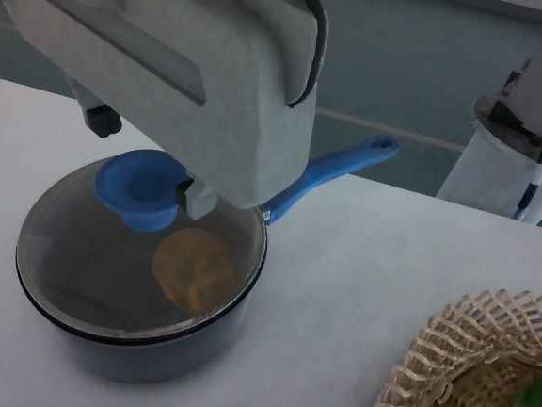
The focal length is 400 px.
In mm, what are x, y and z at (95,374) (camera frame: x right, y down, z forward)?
(-129, 125, 290)

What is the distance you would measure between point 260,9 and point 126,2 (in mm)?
56

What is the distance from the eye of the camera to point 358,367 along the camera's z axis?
33.0 cm

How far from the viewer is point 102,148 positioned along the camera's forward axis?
471mm

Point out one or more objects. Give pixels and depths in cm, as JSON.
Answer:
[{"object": "basket", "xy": [518, 355], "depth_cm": 34.8}, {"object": "dark blue saucepan", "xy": [192, 353], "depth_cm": 27.3}]

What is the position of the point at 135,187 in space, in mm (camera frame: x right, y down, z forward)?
(-87, -11, 255)

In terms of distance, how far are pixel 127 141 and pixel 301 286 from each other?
0.28m

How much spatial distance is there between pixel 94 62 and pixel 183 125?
0.07 m

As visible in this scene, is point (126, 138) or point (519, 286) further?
point (126, 138)

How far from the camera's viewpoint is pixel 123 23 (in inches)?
6.25

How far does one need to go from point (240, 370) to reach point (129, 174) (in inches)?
6.87

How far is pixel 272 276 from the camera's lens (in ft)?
1.25

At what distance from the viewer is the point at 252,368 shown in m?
0.32

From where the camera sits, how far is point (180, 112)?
15.7 cm

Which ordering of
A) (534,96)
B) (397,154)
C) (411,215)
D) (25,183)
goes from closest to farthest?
(25,183) < (411,215) < (534,96) < (397,154)

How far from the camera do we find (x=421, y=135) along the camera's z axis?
2006 mm

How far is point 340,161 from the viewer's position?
0.37m

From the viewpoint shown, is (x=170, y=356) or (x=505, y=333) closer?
(x=170, y=356)
